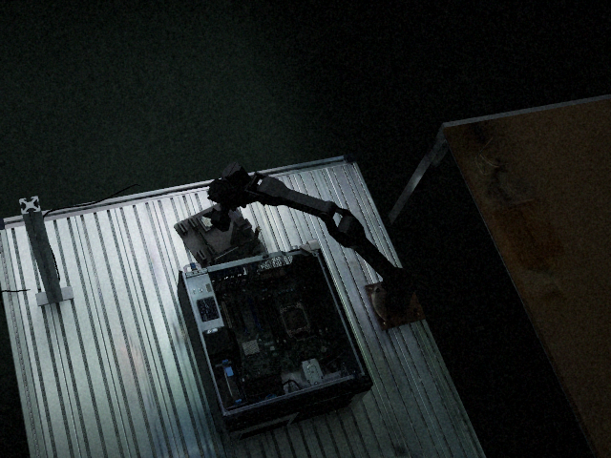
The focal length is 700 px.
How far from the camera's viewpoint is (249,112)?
3520 mm

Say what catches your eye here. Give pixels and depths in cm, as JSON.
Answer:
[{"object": "open computer case", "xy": [297, 348], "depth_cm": 205.0}]

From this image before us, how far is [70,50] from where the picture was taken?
3.483m

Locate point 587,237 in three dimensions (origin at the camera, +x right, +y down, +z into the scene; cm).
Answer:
(104.8, 3.0, 259.5)

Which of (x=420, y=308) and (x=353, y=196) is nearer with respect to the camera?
(x=420, y=308)

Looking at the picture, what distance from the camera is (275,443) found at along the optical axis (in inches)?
76.46

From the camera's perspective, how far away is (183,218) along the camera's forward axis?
2212mm

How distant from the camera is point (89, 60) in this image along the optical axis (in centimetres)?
347.6

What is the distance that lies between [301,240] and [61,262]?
739mm

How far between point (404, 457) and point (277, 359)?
0.454m

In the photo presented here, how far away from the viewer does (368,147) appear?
3.562m

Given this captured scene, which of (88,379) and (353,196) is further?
(353,196)

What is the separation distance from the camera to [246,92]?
3.579 metres

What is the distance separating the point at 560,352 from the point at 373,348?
0.681 metres

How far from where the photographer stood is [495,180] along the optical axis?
2637 millimetres

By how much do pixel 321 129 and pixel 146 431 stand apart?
2.048 meters

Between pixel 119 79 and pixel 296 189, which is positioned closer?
pixel 296 189

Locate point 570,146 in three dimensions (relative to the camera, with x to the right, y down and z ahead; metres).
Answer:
(1.062, -0.331, 2.801)
